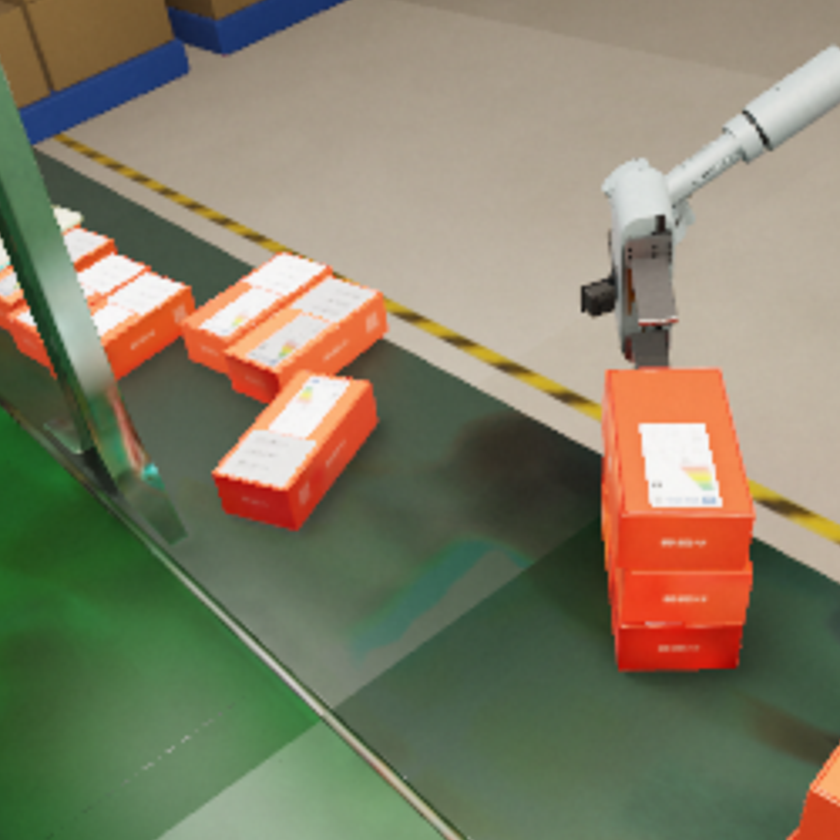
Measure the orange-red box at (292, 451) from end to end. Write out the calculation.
Actual size: about 19.0 cm
Opposite edges: (243, 517), (346, 380)
Size in pixels = sqrt((346 - 243)^2 + (517 - 380)^2) = 171 px
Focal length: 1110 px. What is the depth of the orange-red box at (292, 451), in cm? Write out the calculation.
Depth = focal length * actual size / size in pixels = 1110 * 19.0 / 171 = 123.3 cm
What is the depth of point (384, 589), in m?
1.028
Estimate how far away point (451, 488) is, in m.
1.111
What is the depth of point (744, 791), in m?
0.804
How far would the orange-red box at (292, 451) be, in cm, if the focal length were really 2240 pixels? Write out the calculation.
Depth = focal length * actual size / size in pixels = 2240 * 19.0 / 171 = 248.9 cm
